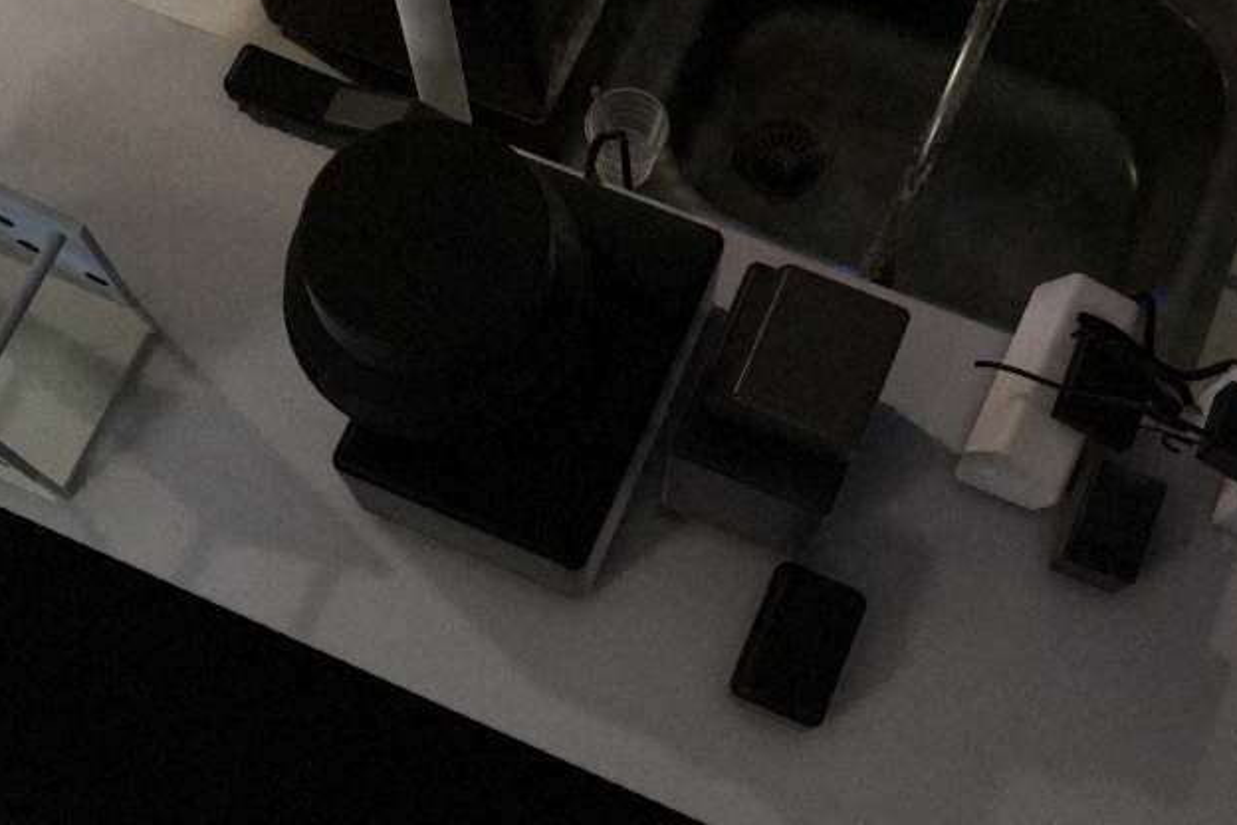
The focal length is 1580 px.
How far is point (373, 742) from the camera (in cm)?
134.8
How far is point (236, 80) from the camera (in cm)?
113.0
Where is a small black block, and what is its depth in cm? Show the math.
Position in the image: (1115, 560)
Edge pixels: (1087, 584), (1128, 468)
Span in pixels = sqrt((1128 - 1087)^2 + (584 - 468)^2) = 123 px
Actual span ≈ 7.8 cm
Distance from the camera = focal length * actual span / span in pixels = 1580 * 7.8 / 123 = 100.2 cm
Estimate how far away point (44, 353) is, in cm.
109.3
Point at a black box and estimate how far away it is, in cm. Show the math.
Position in the image: (734, 433)
Edge pixels: (702, 372), (864, 440)
Span in pixels = sqrt((864 - 702)^2 + (440 - 372)^2) = 176 px
Actual span ≈ 10.5 cm
Distance from the camera = focal length * actual span / span in pixels = 1580 * 10.5 / 176 = 94.3 cm
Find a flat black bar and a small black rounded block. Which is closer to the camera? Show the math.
Flat black bar: pixel (278, 94), depth ≈ 112.7 cm
Small black rounded block: pixel (803, 651), depth ≈ 95.2 cm
Compare the depths: 95.2 < 112.7
Closer to the camera: small black rounded block
